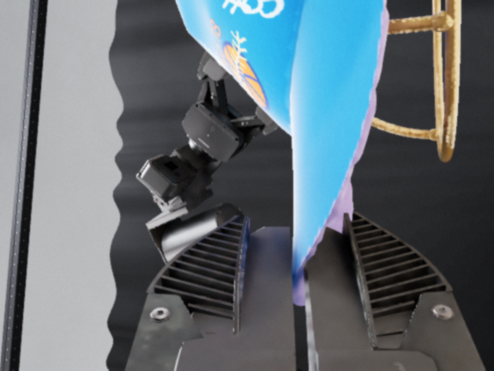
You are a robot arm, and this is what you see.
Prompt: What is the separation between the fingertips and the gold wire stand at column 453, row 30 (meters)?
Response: 0.086

